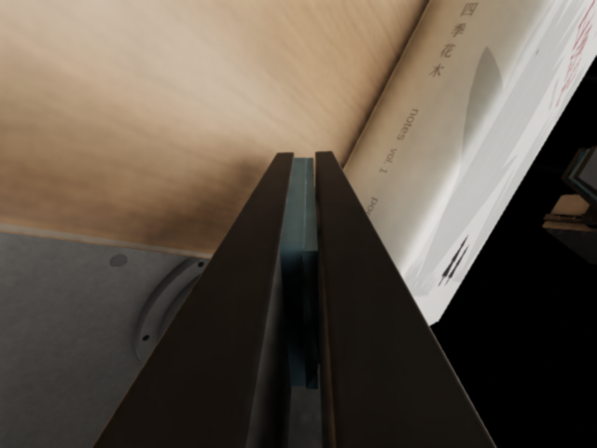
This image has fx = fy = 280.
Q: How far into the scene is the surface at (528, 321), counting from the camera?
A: Roughly 40.3 in.
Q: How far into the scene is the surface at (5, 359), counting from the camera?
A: Roughly 8.2 in.
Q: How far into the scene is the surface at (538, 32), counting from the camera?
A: Roughly 3.1 in.
